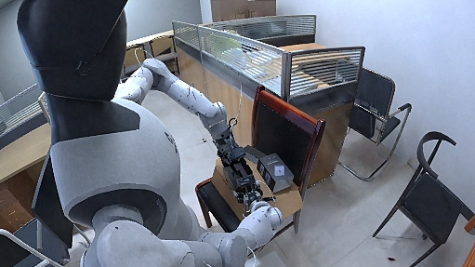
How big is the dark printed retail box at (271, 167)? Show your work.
Real size ≈ 18.8 cm
Edge pixels: (264, 156), (285, 187)
Size in pixels = √((285 − 264)² + (187 − 156)²) = 37 px
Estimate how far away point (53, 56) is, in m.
0.209
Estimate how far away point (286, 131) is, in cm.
102.4
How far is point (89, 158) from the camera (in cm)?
30.8
